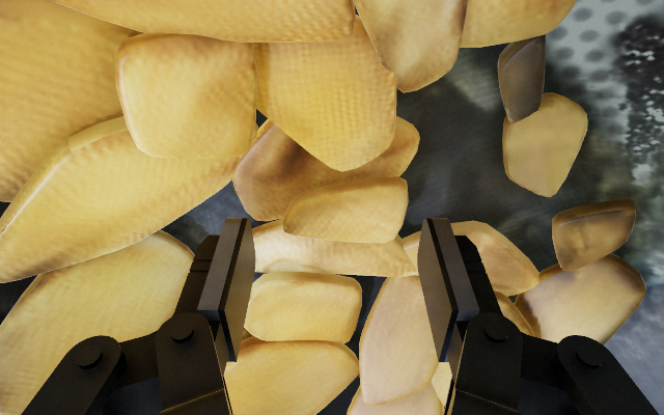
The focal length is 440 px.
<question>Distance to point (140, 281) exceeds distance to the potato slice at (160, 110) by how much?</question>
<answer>2.0 inches</answer>
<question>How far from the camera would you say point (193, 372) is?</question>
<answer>3.6 inches</answer>
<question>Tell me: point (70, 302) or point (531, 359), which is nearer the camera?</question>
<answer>Point (531, 359)</answer>
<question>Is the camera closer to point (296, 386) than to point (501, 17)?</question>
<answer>No</answer>
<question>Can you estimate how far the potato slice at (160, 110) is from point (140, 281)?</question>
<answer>2.9 inches</answer>
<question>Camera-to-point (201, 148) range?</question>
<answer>4.5 inches</answer>
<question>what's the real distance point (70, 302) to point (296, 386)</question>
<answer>3.7 inches</answer>
